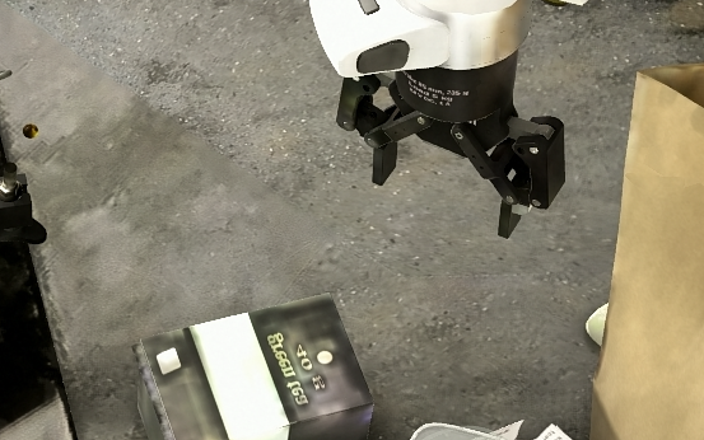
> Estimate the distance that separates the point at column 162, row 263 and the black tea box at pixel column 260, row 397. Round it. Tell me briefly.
Estimated: 0.2 metres.
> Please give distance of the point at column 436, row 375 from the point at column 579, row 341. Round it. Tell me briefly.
Roughly 0.1 metres.
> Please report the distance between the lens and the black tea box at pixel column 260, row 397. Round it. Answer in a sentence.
The depth is 1.4 metres.
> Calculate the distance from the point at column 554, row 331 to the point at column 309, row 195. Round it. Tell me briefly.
Roughly 0.2 metres in a straight line.
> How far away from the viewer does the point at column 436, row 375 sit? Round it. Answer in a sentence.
It's roughly 1.6 metres from the lens.
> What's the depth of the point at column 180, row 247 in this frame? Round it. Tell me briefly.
Estimated at 1.6 metres.
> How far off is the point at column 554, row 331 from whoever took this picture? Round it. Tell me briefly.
About 1.6 metres.
